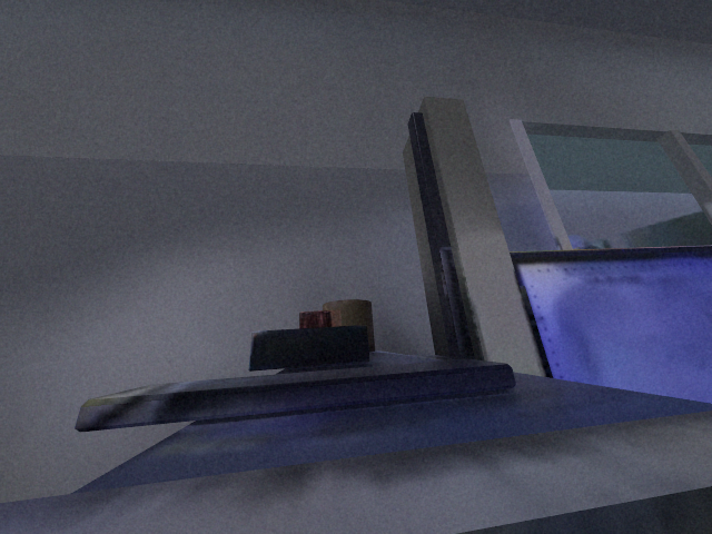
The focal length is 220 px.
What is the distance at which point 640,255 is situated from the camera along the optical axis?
12.21 inches

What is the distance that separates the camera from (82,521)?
0.89 inches

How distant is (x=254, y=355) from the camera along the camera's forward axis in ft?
0.570

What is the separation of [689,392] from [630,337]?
7.8 centimetres

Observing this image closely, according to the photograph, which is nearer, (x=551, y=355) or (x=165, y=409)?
(x=165, y=409)

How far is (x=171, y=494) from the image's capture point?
26 mm

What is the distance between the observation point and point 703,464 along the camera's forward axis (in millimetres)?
25

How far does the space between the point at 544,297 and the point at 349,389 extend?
1.048 feet

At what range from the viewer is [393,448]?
0.038 metres

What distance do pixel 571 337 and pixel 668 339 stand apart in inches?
5.09

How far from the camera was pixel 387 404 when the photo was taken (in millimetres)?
65

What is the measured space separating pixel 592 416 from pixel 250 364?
18.6 cm

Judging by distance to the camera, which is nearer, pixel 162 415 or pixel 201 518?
pixel 201 518

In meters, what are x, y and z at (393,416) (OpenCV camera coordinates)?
(0.009, 0.037, 0.054)

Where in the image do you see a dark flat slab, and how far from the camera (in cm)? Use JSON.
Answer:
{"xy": [248, 394], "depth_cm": 6.0}

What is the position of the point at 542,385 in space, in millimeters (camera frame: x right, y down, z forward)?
(63, 40, 75)

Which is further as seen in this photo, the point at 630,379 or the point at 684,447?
the point at 630,379

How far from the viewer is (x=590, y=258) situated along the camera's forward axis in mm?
301
